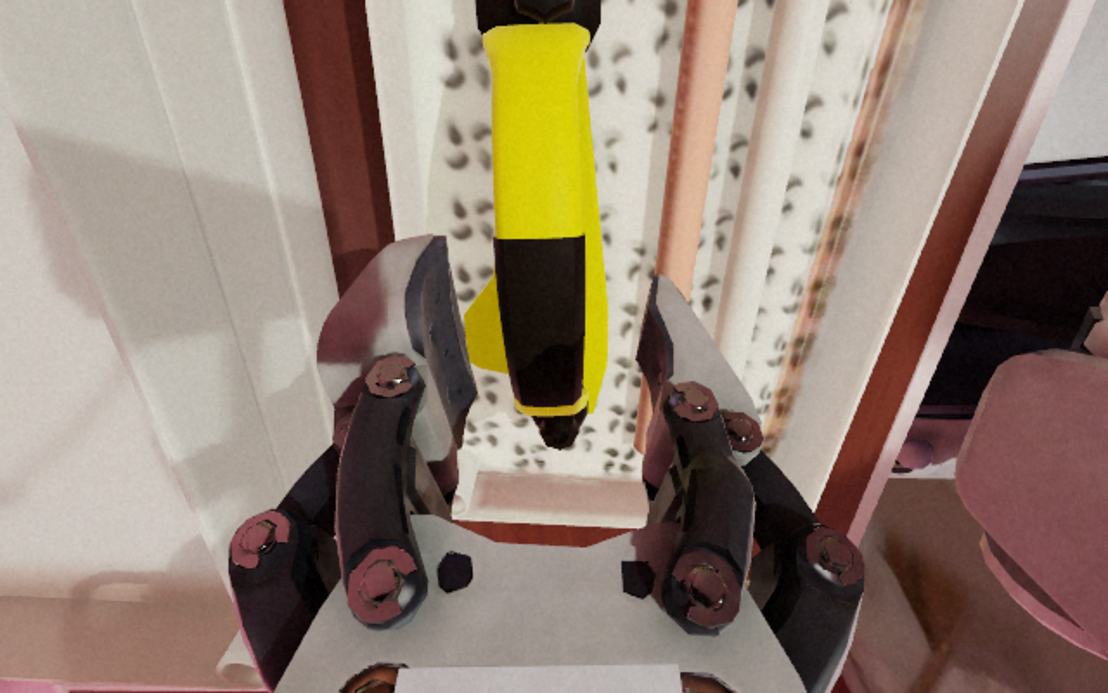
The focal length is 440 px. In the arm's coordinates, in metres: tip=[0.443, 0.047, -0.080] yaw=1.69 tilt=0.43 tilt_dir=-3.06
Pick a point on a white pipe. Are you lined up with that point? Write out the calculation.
White pipe: at (774, 153)
Spot straight below the gripper: (556, 270)
Offset right in the image ≈ 0.074 m
Offset up in the image ≈ 0.031 m
Image right, in the arm's axes = (cos(yaw), sin(yaw)) = (cos(1.69), sin(1.69)) = (-0.119, 0.993)
Image up, in the arm's axes = (-sin(yaw), cos(yaw)) = (-0.993, -0.119)
Move = offset right * image right + offset up * image up = 0.074 * (-0.119, 0.993) + 0.031 * (-0.993, -0.119) = (-0.040, 0.070) m
Target = tip + move = (0.443, 0.047) + (-0.040, 0.070) = (0.403, 0.117) m
Distance to move = sqrt((-0.040)^2 + 0.070^2) = 0.081 m
Lined up (within 0.02 m)? 0.081 >= 0.02, so no
